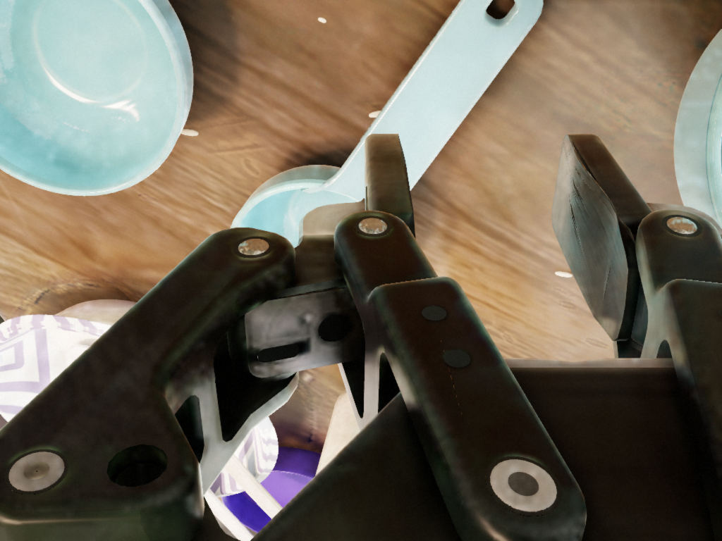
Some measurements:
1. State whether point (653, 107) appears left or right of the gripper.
right
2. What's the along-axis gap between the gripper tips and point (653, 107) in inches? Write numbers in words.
three inches
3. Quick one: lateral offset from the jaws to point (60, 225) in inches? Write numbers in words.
six inches left
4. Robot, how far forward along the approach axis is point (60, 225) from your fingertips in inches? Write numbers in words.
six inches
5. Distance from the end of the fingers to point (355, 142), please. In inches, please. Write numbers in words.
five inches
